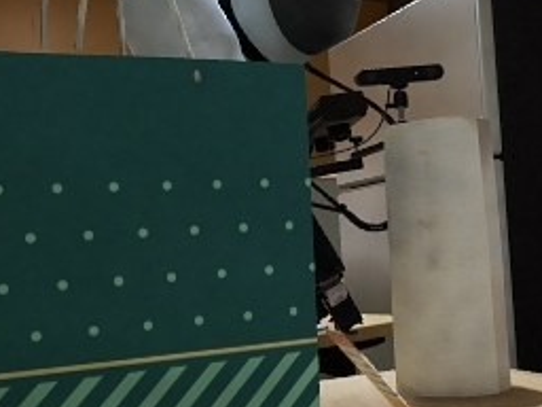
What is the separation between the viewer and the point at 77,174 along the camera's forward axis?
14.75 inches

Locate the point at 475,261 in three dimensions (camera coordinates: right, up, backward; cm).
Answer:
(20.7, -6.0, -71.3)

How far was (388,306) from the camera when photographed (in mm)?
2315

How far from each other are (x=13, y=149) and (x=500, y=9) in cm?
186.7

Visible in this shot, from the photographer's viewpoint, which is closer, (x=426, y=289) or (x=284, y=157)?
(x=284, y=157)

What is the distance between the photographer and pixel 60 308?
0.37 m

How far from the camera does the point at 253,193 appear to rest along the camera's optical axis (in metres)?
0.41

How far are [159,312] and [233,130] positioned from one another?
0.11 metres

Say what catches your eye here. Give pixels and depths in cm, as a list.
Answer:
- green paper bag (130, 378): 37.8 cm
- white paper towel roll (439, 297): 71.0 cm

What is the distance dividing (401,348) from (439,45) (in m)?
1.53

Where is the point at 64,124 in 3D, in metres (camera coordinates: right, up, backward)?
(-0.111, 0.042, -0.374)

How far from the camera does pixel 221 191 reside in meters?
0.41

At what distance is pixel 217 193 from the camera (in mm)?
405

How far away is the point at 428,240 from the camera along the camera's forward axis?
71.8 cm

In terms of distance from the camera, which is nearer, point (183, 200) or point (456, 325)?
point (183, 200)

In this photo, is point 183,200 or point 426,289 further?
point 426,289

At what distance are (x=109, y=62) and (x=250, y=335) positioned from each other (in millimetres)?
175

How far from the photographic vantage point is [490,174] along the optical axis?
73.9 centimetres
